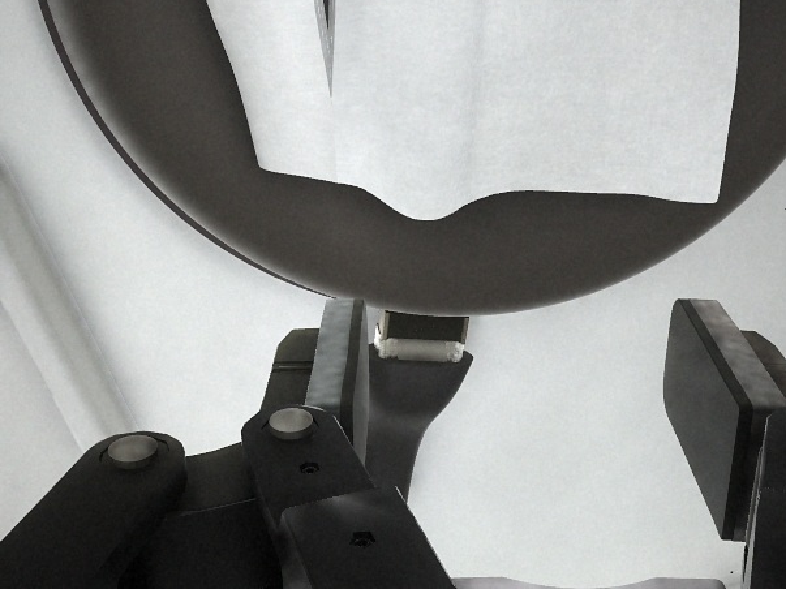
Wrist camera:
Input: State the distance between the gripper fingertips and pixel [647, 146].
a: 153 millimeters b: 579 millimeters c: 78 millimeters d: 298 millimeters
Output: a: 153 millimeters
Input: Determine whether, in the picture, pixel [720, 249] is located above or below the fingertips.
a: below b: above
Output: b: above
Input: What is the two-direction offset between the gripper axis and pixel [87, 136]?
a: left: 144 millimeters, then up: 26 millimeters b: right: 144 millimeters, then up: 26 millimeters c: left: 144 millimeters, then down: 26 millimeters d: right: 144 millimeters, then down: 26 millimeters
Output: c: left: 144 millimeters, then down: 26 millimeters
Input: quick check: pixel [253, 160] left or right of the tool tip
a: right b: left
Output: b: left
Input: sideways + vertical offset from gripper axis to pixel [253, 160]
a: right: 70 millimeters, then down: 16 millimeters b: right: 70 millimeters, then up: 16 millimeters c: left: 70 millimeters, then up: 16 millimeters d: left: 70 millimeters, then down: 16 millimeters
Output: d: left: 70 millimeters, then down: 16 millimeters
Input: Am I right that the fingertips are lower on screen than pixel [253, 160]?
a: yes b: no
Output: a: yes
